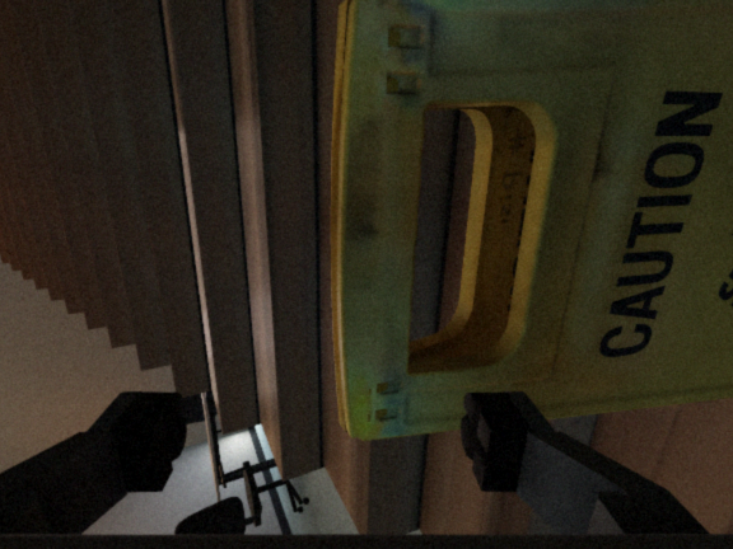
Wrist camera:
How far back from the spot at pixel (69, 460) is the spot at pixel (508, 81) along the optical axis?
Roughly 9.4 cm.
How far back from the spot at pixel (233, 169) is the spot at pixel (183, 281) along the optical axis?
Roughly 30.8 cm.
How far back from the spot at pixel (362, 169) is the spot at pixel (475, 331) along the optical axis?
Roughly 12.2 cm.
Find the distance between the spot at pixel (69, 460) and the spot at pixel (233, 169).
Roughly 118.6 cm.
what depth is the spot at pixel (391, 542) at
Roughly 5.4 cm.
I'd like to know the distance between the spot at pixel (391, 542) and the spot at pixel (475, 331).
Roughly 24.0 cm.
